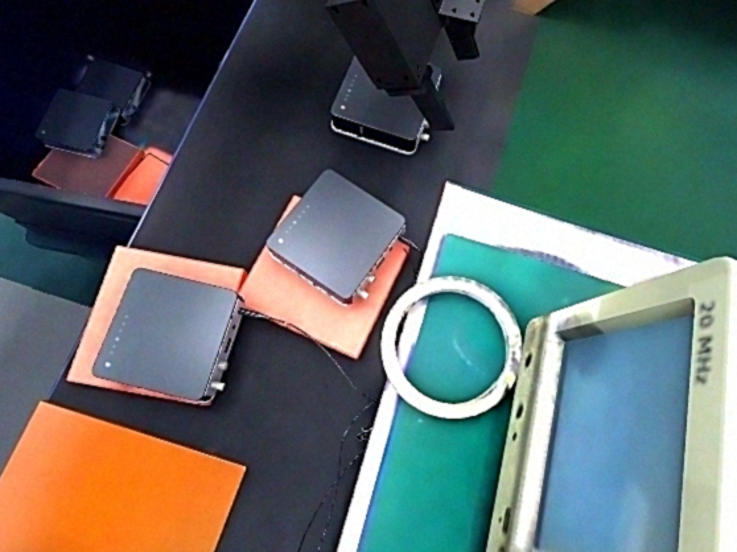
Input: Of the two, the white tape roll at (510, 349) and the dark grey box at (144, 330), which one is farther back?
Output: The farther one is the dark grey box.
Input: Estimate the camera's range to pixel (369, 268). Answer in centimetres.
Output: It's roughly 45.4 centimeters from the lens.
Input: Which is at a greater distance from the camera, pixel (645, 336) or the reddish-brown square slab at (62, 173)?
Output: The reddish-brown square slab at (62, 173) is further away.
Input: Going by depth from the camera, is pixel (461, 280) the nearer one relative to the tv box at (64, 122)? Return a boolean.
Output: true
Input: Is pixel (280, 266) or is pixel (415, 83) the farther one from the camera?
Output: Pixel (280, 266) is farther.
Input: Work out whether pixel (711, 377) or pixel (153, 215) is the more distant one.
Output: I'd go with pixel (153, 215).
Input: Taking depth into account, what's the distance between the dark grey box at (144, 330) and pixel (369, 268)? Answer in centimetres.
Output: Approximately 21.9 centimeters.
